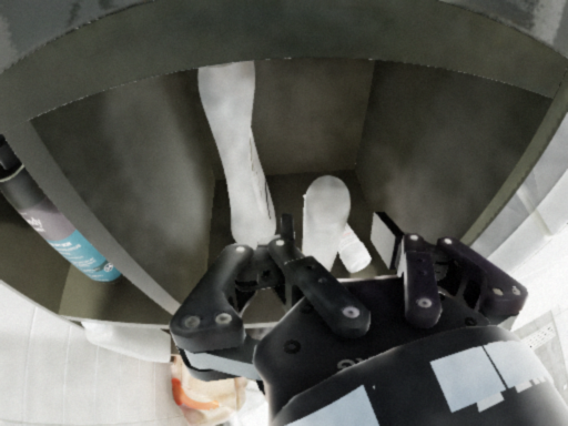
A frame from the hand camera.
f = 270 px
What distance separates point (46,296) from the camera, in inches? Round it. 8 in
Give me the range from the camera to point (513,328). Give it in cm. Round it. 54 cm
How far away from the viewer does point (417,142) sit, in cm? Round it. 19 cm
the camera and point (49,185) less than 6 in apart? yep
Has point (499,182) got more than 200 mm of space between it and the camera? nope
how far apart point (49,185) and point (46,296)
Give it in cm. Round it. 26 cm
